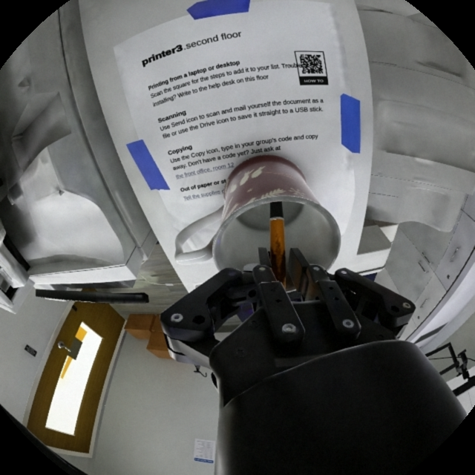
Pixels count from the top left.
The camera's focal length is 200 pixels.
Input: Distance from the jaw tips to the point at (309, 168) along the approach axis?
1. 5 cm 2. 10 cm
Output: 1. 5 cm
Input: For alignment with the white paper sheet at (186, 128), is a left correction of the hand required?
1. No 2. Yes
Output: 2. Yes
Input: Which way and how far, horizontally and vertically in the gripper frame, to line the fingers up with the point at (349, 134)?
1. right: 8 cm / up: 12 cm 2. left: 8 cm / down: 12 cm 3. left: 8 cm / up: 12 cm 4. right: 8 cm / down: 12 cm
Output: 1. right: 8 cm / up: 12 cm
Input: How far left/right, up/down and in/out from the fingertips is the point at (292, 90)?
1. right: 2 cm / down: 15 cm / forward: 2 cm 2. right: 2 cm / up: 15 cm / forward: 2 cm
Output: 2. right: 2 cm / up: 15 cm / forward: 2 cm
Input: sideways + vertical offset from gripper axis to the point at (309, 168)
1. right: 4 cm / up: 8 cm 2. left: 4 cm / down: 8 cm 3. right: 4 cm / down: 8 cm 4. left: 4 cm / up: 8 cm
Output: 1. right: 4 cm / up: 8 cm
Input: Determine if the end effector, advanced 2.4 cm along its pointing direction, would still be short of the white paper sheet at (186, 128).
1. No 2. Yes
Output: 2. Yes
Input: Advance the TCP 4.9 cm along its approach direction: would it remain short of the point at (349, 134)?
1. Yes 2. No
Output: 2. No
